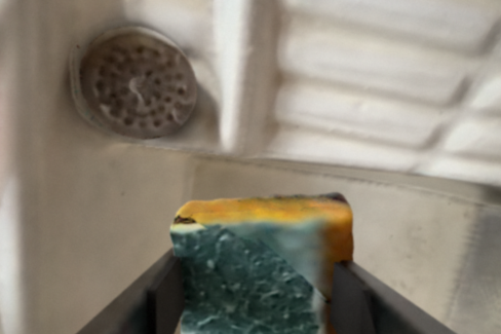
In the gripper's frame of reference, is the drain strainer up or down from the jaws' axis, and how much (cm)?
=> 10.4 up
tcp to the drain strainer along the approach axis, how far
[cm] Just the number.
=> 2.9
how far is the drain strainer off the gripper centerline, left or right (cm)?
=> 5.2 left
